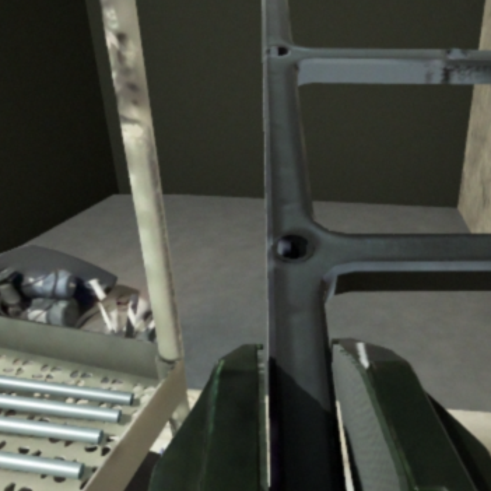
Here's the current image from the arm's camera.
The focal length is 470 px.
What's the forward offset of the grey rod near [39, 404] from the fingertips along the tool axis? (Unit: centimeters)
16.2 centimeters.
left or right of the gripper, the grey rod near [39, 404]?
Left.
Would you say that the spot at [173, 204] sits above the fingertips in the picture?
Yes.
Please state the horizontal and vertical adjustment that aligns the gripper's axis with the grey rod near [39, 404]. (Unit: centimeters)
15.4 centimeters left and 14.0 centimeters down.
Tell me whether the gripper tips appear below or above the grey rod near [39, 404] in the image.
Above.
